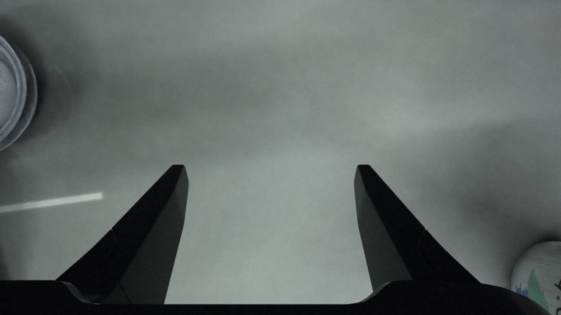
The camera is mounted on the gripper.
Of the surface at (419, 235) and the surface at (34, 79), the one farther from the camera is the surface at (34, 79).
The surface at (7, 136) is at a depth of 257 millimetres.
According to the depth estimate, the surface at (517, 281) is 256 millimetres from the camera.
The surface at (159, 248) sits 111 millimetres from the camera.
